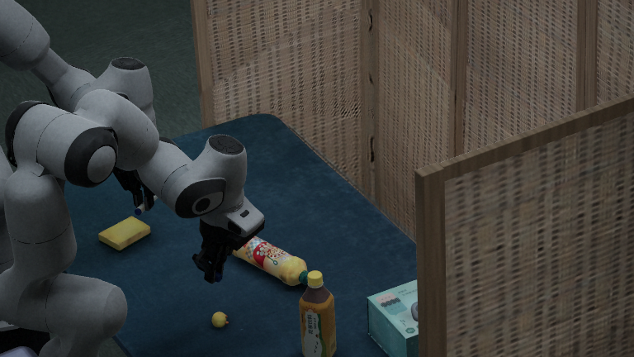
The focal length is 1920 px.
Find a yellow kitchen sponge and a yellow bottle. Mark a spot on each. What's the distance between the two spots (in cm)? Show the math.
Yellow kitchen sponge: pixel (136, 232), depth ≈ 422.1 cm
Yellow bottle: pixel (281, 268), depth ≈ 404.3 cm
Offset in the image plane ≈ 32.8 cm
Depth offset = 422.1 − 404.3 = 17.8 cm
Straight-line distance = √(offset in the image plane² + depth offset²) = √(32.8² + 17.8²) = 37.3 cm
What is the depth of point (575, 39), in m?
3.865
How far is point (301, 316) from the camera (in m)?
3.790
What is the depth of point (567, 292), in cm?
286.7
